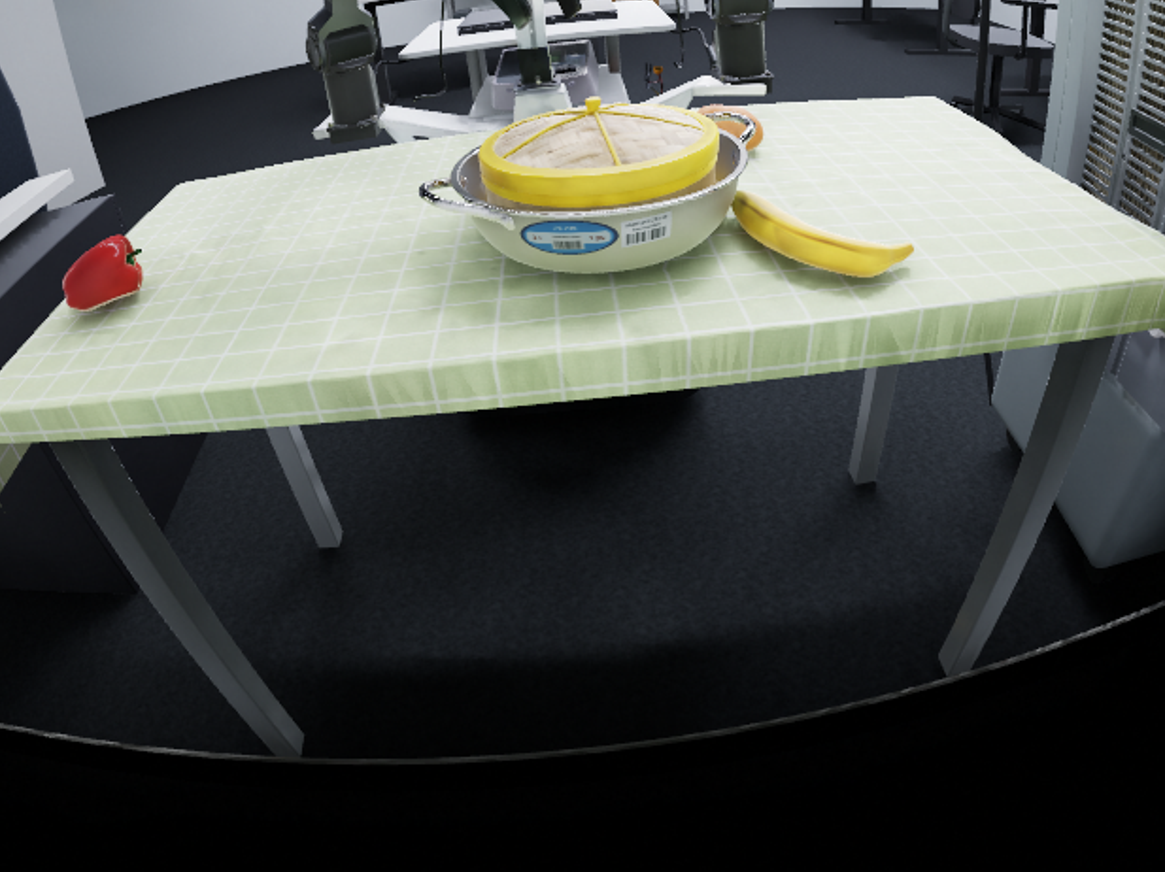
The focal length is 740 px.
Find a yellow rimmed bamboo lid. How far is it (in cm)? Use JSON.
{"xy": [612, 165], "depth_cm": 58.3}
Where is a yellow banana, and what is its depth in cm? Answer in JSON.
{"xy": [752, 204], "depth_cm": 63.3}
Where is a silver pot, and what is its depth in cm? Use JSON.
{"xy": [667, 236], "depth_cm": 58.8}
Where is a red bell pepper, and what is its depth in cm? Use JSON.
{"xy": [123, 276], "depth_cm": 67.0}
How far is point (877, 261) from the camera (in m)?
0.556
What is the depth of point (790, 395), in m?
1.602
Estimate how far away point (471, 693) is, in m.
1.055
